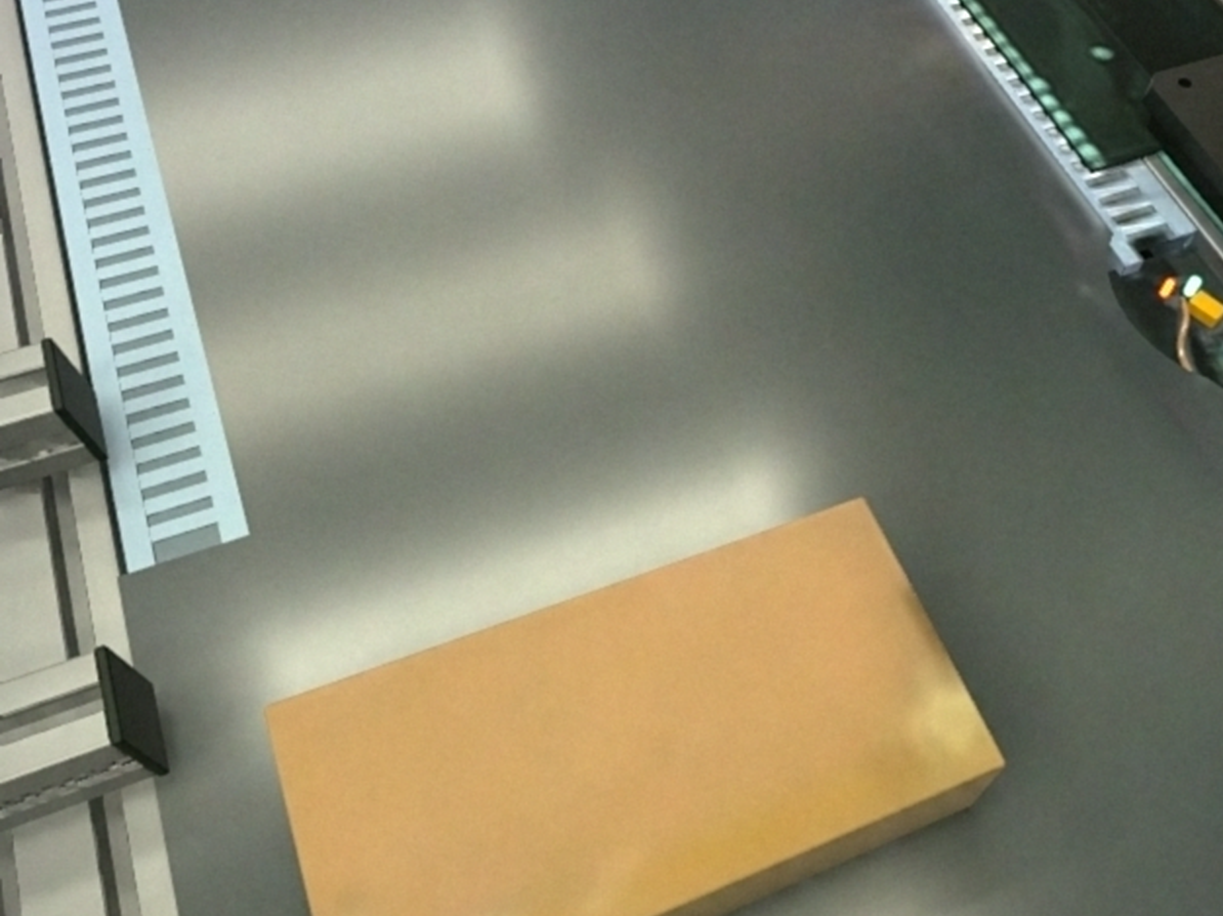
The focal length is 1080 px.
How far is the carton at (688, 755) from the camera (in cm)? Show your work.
Real size ≈ 17.6 cm
Edge pixels: (307, 890), (953, 662)
Size in pixels = √((953 − 307)² + (890 − 662)²) = 685 px
Depth = focal length × real size ÷ size in pixels = 1080 × 17.6 ÷ 685 = 27.7 cm
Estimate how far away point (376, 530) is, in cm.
36.3
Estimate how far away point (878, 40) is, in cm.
49.0
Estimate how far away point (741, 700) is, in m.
0.293
